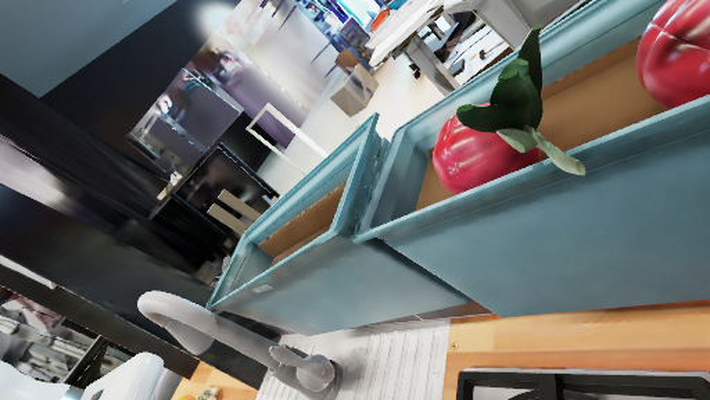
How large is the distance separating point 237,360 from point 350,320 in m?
0.28

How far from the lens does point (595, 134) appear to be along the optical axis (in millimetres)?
137

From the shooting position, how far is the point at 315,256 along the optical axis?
210 mm

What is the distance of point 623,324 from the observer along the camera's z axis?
0.711ft

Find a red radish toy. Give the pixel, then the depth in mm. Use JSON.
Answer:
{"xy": [463, 164], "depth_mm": 135}

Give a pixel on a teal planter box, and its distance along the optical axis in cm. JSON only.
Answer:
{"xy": [302, 277], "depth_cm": 24.1}

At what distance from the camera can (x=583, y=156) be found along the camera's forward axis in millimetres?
103

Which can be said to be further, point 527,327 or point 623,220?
point 527,327

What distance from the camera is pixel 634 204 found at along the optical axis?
0.12 metres

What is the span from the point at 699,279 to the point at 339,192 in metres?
0.21

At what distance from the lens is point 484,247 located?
16.4 centimetres

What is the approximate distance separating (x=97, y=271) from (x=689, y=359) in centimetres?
55.9

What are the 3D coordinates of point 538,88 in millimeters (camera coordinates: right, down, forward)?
(63, -38, 115)

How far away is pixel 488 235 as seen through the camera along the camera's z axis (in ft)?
0.51

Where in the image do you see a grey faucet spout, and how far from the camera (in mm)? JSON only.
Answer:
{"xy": [174, 309], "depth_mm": 317}

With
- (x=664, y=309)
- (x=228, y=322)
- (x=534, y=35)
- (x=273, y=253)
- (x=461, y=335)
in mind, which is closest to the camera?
(x=534, y=35)

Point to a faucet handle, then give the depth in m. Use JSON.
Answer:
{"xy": [322, 375], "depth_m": 0.323}

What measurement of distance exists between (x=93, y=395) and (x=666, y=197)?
344 mm

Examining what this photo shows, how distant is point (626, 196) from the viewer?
0.12 meters

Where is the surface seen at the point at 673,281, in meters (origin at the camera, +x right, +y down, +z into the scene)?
(0.140, 0.036, 0.148)

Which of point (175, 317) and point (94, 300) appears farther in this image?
point (94, 300)
